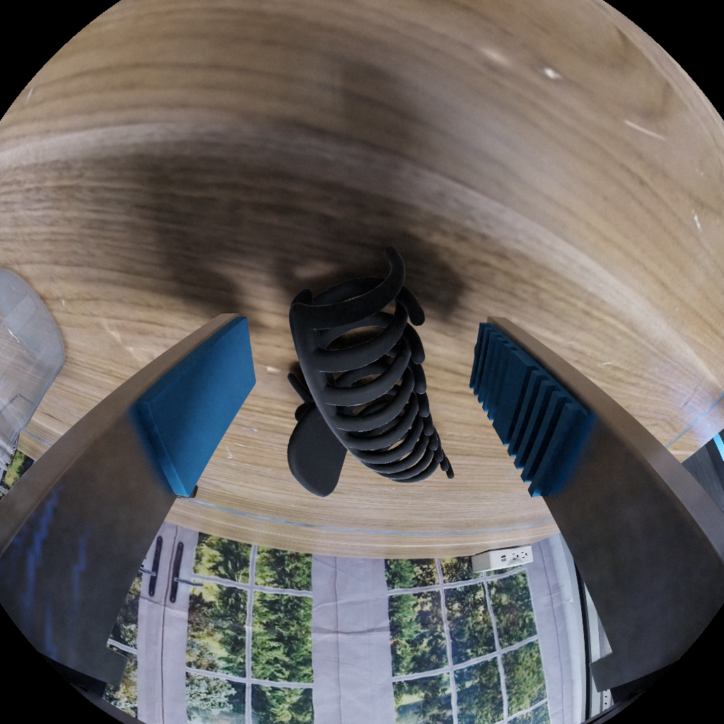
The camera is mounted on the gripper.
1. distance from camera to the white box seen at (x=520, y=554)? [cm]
Approx. 53.3 centimetres
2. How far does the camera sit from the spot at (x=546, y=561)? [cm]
Approx. 55.2 centimetres
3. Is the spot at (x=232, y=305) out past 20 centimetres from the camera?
No
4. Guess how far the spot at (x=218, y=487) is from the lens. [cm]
Approx. 23.8 centimetres
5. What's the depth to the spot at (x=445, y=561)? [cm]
Approx. 56.3 centimetres
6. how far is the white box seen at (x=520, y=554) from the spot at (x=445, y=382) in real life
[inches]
Approx. 27.1 inches
